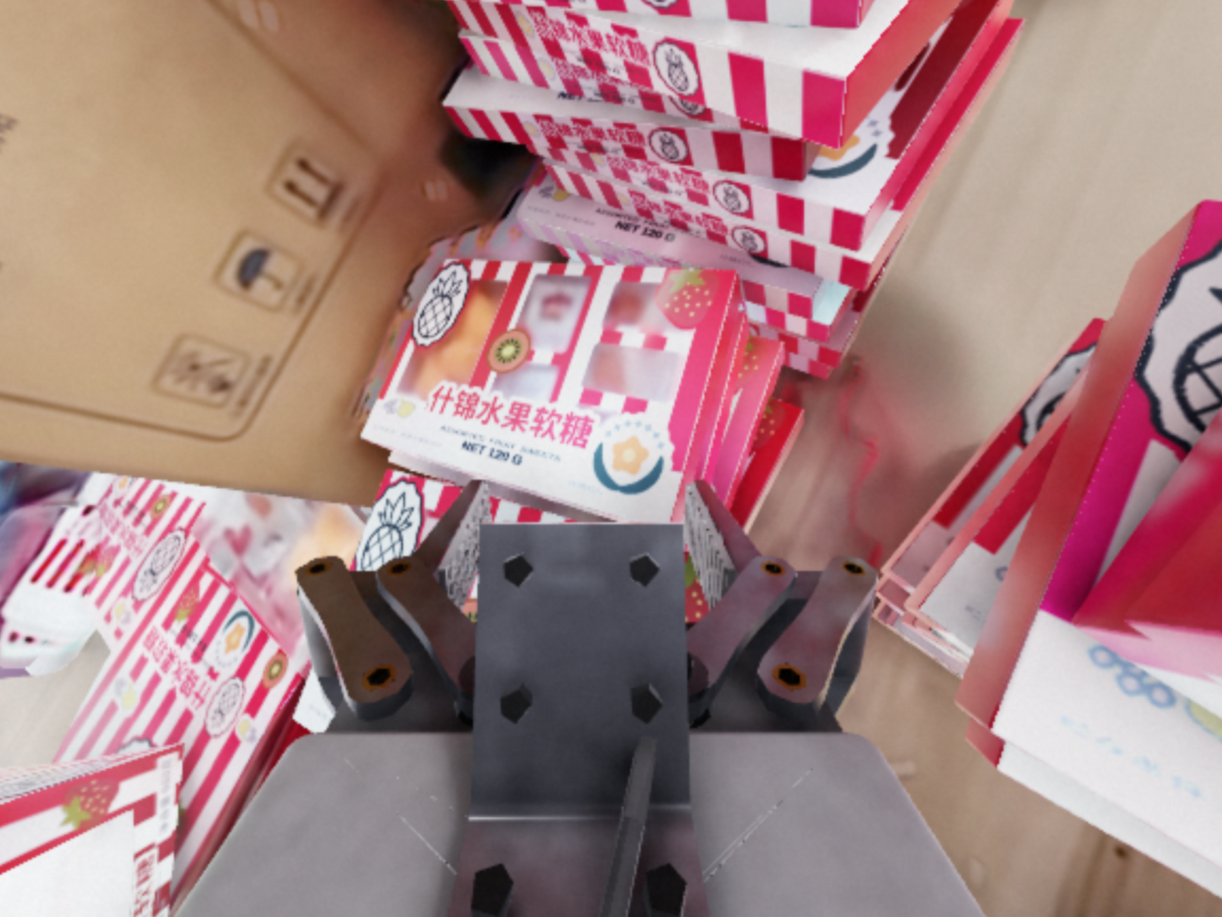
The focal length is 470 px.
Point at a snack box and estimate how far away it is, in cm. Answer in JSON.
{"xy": [624, 440], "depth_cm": 22.1}
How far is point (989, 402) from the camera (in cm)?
29.3
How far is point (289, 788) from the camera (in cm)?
6.3
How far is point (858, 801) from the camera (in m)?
0.06
